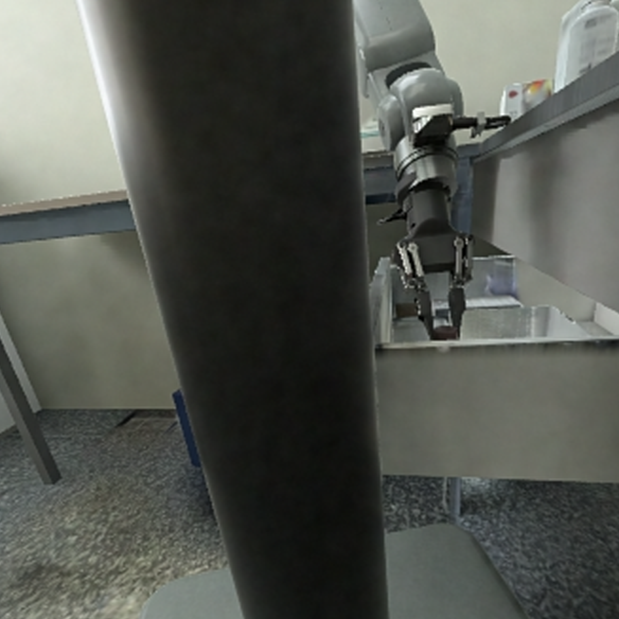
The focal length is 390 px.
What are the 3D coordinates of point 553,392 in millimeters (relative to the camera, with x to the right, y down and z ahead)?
(197, 73, 292)

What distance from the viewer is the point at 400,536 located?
634mm

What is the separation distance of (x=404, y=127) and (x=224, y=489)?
45.3 cm

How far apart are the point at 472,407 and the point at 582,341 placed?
95 millimetres

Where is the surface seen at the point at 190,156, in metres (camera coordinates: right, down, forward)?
(-0.048, -0.058, 0.174)

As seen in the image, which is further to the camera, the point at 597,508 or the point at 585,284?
the point at 597,508

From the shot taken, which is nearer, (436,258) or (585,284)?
(585,284)

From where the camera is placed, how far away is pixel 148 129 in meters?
0.178

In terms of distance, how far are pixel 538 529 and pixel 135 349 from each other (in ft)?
5.489

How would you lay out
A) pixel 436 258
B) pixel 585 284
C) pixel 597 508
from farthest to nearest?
pixel 597 508
pixel 436 258
pixel 585 284

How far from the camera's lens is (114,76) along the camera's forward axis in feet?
0.595

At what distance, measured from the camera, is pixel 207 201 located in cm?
17.8

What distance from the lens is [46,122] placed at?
1.602 metres

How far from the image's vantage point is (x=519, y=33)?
1.201 metres

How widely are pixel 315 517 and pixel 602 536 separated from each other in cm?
105.0

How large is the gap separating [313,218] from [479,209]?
855 millimetres

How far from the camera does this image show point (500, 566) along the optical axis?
0.795 metres

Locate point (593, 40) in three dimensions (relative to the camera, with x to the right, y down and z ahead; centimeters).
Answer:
(26.4, -23.5, 38.6)

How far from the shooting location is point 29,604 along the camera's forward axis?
86.5cm

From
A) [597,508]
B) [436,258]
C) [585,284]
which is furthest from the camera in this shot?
[597,508]

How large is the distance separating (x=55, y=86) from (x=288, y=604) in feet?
6.065

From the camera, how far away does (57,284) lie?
1780mm
